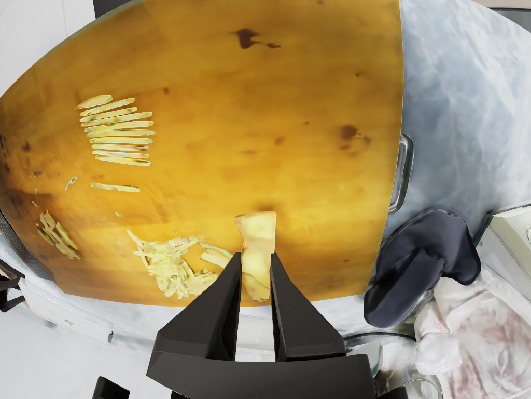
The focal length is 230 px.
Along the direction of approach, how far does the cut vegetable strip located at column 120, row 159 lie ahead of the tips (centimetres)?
6.5
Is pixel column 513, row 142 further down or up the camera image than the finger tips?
up
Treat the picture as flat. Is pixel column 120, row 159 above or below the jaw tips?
above
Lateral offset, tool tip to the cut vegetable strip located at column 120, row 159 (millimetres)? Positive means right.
-118
